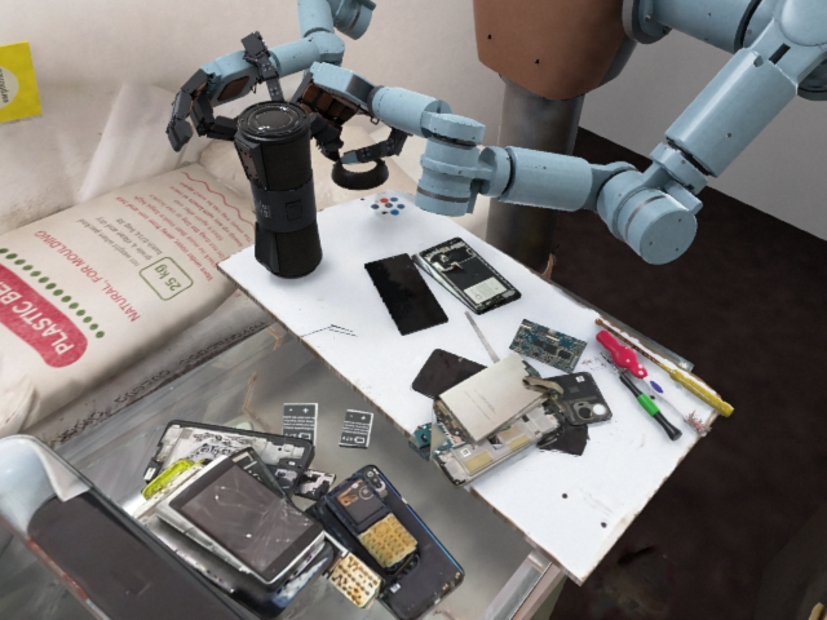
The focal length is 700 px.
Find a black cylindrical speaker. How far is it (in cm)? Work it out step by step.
Position in the image: (290, 215)
Edge pixels: (269, 100), (286, 278)
Size in pixels = √((286 − 269)² + (278 − 100)²) = 179 px
Actual size ≈ 24.2 cm
Distance from the camera = focal length × actual size / size in pixels = 700 × 24.2 / 179 = 94.6 cm
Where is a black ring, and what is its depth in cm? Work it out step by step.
Position in the image: (337, 177)
Edge pixels: (331, 173), (388, 175)
Size in pixels = √((388 − 331)² + (175 − 173)²) = 57 px
Actual size ≈ 8.2 cm
Distance from the camera = focal length × actual size / size in pixels = 700 × 8.2 / 57 = 100.7 cm
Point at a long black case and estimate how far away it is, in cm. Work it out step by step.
Position in the image: (92, 522)
Edge pixels: (66, 588), (131, 515)
Size in pixels = √((131 − 66)² + (588 − 515)²) = 98 px
Actual size ≈ 8.9 cm
Distance from the camera = focal length × actual size / size in pixels = 700 × 8.9 / 98 = 63.6 cm
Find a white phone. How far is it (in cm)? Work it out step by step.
Position in the image: (231, 534)
Edge pixels: (214, 557), (267, 484)
Size in pixels = √((267 − 214)² + (557 − 484)²) = 90 px
Actual size ≈ 8.5 cm
Distance from the camera = focal length × actual size / size in pixels = 700 × 8.5 / 90 = 66.1 cm
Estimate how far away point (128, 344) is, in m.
1.385
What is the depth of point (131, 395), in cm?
157.6
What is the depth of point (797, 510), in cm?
203.2
